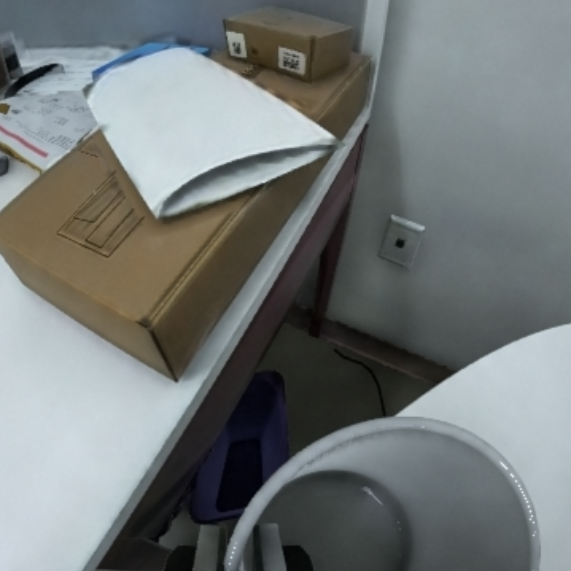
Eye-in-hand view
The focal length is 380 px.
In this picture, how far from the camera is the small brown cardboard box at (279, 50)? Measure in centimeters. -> Looks like 35.4 centimeters.
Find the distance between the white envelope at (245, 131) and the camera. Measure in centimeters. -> About 26.2 centimeters.
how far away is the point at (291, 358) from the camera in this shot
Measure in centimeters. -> Around 107.5 centimeters.
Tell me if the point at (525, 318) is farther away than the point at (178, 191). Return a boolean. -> true
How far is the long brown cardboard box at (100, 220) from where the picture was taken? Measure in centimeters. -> Somewhere near 23.7 centimeters.
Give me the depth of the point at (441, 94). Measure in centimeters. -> I'd say 48.1 centimeters.
